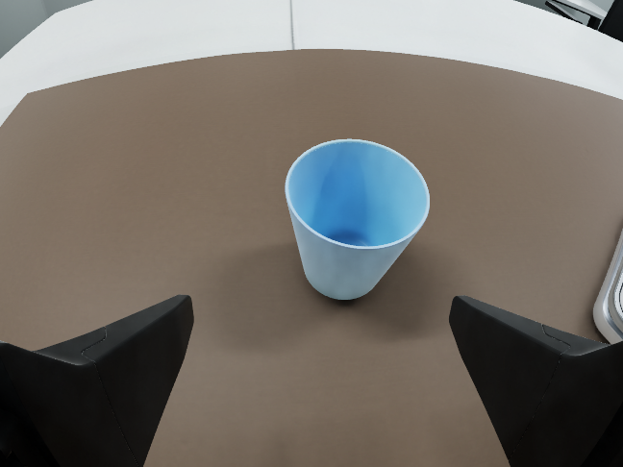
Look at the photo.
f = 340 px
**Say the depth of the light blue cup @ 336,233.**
approximately 25.2 cm

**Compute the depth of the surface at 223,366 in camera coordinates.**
approximately 19.9 cm

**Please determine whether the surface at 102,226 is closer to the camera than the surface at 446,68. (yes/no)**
yes

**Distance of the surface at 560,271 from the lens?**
approximately 24.6 cm

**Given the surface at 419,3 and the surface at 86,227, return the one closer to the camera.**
the surface at 86,227

